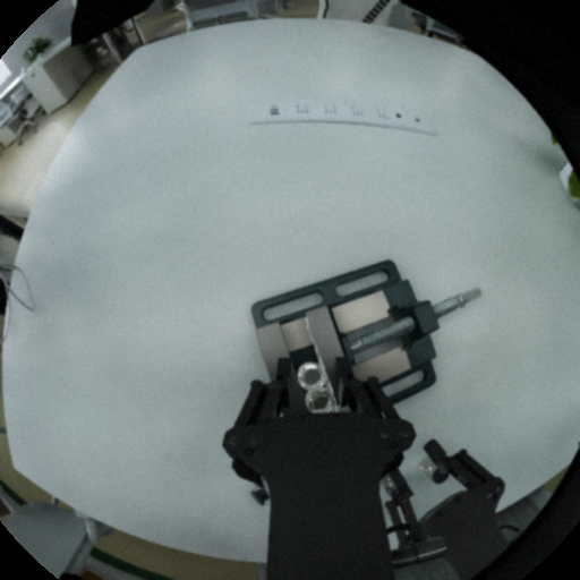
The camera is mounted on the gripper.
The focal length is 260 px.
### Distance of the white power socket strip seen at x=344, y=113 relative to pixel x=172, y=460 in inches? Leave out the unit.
19.7

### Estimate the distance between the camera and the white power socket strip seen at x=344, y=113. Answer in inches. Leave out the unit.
12.4

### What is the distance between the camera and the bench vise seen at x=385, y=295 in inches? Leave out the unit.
8.8

